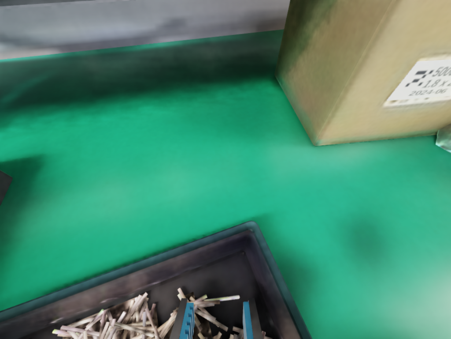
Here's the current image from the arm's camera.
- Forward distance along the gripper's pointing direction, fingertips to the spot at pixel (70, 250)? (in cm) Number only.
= 4.3
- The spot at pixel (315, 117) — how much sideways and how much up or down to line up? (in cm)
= right: 10.5, up: 11.3
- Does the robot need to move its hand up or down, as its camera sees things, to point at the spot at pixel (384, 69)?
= up
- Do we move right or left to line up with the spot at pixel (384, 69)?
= right
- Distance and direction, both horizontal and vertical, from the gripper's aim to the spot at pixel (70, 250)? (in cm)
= left: 12.1, up: 0.7
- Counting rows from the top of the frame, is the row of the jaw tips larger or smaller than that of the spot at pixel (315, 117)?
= larger
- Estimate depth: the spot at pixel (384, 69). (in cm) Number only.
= 14.7
